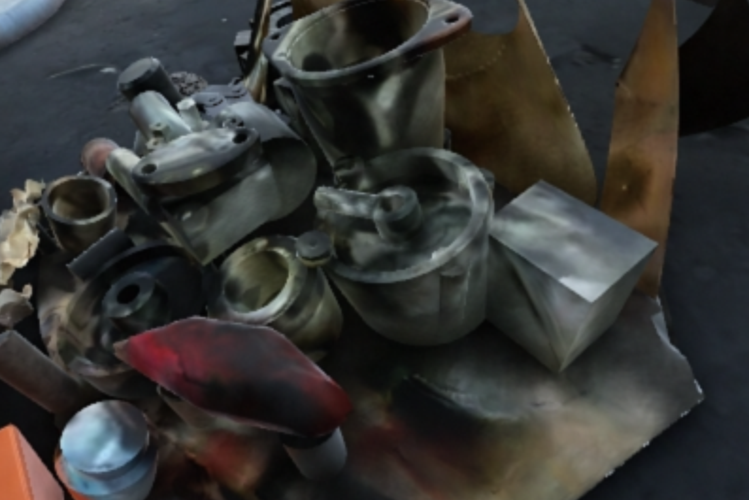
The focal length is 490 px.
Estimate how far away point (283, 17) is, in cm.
29.3
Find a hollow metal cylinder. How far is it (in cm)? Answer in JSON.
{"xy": [370, 99], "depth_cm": 16.5}
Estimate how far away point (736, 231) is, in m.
0.202
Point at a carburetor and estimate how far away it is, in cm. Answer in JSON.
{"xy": [244, 153], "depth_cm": 17.3}
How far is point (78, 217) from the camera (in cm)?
24.7
